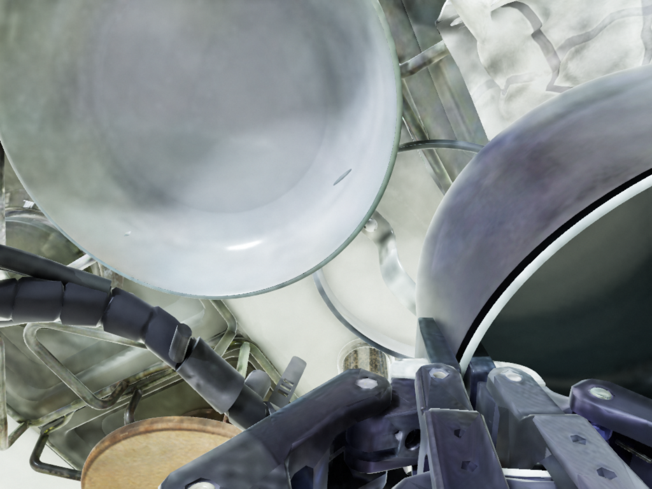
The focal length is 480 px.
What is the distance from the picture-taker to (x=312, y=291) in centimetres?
33.8

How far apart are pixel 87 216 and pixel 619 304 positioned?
11.10 inches

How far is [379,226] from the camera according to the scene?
0.912 ft

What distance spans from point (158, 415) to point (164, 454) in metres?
0.08

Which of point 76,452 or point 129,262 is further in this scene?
point 76,452

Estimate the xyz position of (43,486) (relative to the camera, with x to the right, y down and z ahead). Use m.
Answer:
(-0.258, 0.221, 0.439)

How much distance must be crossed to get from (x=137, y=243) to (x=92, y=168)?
2.03 inches

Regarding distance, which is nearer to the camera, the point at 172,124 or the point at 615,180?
the point at 615,180

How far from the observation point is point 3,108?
246 mm

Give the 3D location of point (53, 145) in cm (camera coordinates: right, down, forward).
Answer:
(-15.3, -5.6, 27.1)

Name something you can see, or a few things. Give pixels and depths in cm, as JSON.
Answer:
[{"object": "stove grate", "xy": [427, 59], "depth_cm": 23.3}]

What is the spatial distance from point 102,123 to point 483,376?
0.26 meters

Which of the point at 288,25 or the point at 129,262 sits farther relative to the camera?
the point at 129,262

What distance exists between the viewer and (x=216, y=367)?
5.18 inches

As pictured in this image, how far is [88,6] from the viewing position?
25.4cm

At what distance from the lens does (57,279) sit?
0.12 meters

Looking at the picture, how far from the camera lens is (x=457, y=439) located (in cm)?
8.8

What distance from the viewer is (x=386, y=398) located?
0.11 m
